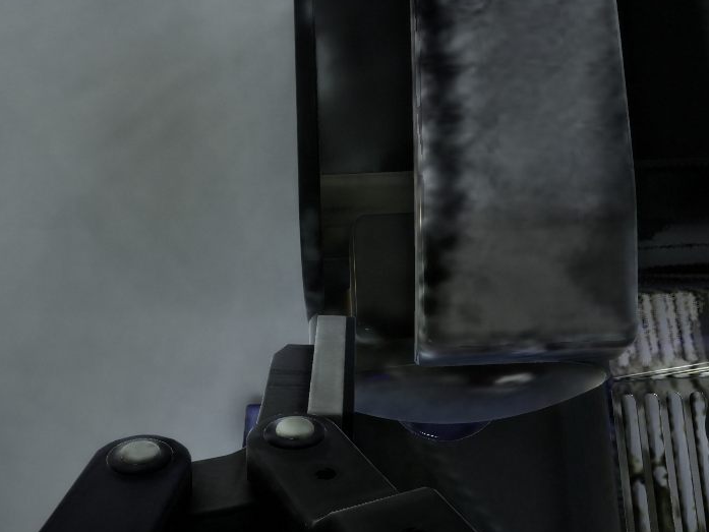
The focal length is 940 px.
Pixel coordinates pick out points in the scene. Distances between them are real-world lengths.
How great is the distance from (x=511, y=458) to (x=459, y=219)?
252mm

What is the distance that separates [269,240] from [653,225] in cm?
26.7

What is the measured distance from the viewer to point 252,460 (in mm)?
113

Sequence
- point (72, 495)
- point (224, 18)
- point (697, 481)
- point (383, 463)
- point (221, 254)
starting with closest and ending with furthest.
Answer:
point (72, 495)
point (697, 481)
point (383, 463)
point (221, 254)
point (224, 18)

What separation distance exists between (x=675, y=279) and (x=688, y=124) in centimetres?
3.2

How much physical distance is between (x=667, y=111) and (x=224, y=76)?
306mm

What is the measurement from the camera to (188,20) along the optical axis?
1.541 ft

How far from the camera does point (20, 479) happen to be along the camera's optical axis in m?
0.402

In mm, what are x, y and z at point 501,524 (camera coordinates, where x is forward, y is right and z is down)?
(389, 61, 107)

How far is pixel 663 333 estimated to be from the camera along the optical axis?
247 mm

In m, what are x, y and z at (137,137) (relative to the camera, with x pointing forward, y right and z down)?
(0.450, -0.105, -0.062)

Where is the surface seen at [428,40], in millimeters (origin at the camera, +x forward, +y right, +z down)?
(177, 14, -43)

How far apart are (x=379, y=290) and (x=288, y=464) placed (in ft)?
0.248

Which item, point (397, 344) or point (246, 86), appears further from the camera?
point (246, 86)

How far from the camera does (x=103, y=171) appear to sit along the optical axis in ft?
1.460

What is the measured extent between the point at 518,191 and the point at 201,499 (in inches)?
3.29

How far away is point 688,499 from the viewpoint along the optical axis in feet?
1.073

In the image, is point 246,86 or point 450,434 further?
point 246,86

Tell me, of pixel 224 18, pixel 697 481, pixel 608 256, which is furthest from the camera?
pixel 224 18

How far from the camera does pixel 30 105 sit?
45.5 centimetres

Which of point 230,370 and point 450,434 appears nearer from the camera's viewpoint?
point 450,434

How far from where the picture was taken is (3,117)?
45.3 centimetres

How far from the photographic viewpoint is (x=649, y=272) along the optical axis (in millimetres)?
193
